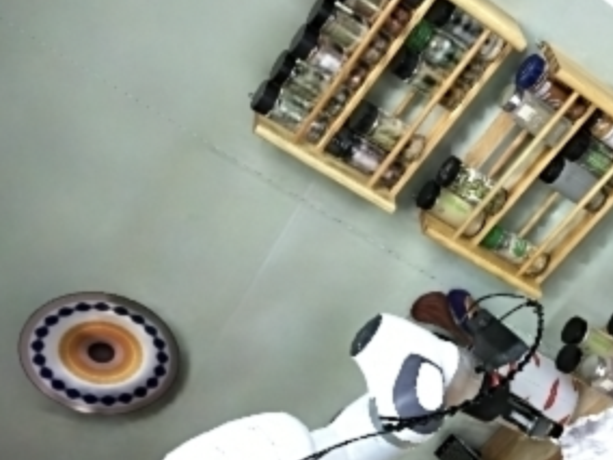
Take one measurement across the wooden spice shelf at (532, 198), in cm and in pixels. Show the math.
Physical size ≈ 32.9 cm
Endpoints: (483, 267), (611, 88)
Apparent size = √((611 − 483)² + (267 − 88)²) = 220 px
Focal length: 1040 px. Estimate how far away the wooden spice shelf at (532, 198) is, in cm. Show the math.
Distance from the camera = focal length × physical size / apparent size = 1040 × 32.9 / 220 = 155.5 cm
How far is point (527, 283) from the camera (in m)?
1.649
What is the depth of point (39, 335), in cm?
168.2
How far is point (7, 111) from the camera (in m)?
1.482
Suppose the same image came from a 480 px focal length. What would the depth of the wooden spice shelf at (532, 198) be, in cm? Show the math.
Distance from the camera = focal length × physical size / apparent size = 480 × 32.9 / 220 = 71.8 cm
